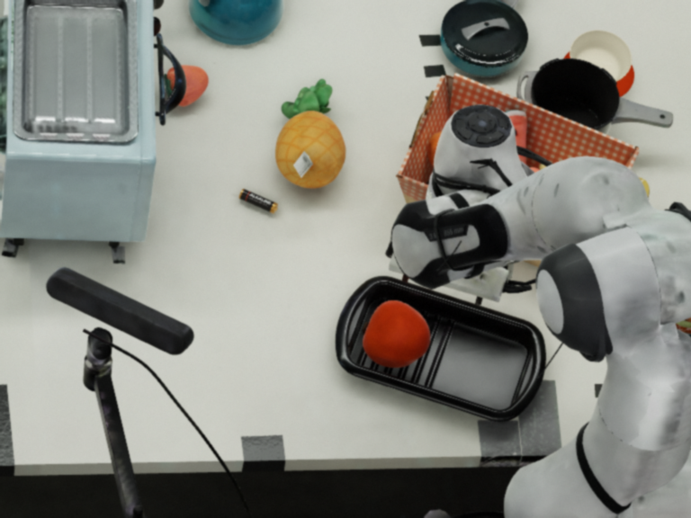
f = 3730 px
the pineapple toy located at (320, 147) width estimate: 0.3 feet
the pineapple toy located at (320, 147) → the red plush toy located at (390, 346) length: 1.0 feet
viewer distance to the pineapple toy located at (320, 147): 15.2 feet
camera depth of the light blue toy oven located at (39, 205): 14.8 feet
